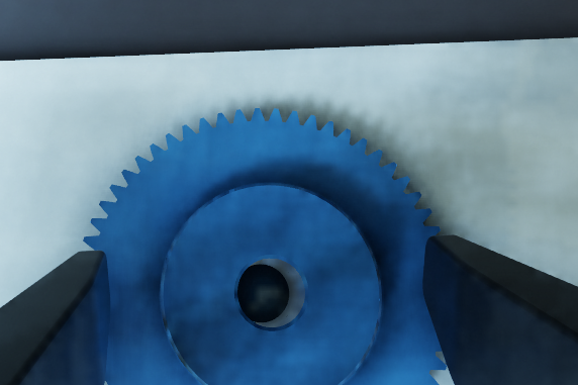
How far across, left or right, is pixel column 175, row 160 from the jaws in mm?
left 14 millimeters
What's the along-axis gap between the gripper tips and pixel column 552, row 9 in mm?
48 millimeters
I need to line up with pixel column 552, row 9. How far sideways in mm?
right 63 millimeters
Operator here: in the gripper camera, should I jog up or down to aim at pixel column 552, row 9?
up
